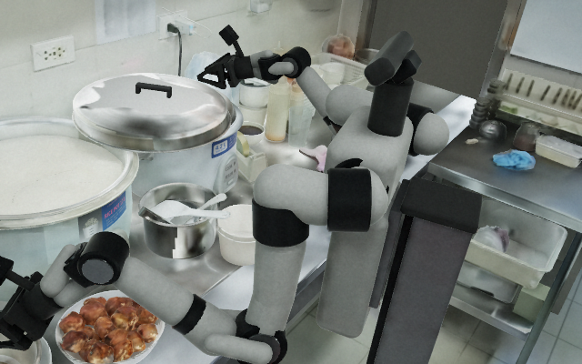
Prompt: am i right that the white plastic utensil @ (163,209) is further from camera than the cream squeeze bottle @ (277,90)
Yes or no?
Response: No

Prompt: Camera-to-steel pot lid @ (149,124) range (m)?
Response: The steel pot lid @ (149,124) has a depth from the camera of 1.34 m.

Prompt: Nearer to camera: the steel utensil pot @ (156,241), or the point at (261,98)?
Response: The steel utensil pot @ (156,241) and the point at (261,98) differ in depth, and the closer of them is the steel utensil pot @ (156,241).

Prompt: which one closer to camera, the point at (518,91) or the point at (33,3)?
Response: Of the point at (518,91) and the point at (33,3), the one in front from the camera's view is the point at (33,3).

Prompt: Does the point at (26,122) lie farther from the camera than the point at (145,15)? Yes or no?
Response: No

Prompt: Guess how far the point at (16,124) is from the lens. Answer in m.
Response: From the look of it, the point at (16,124) is 1.38 m from the camera.

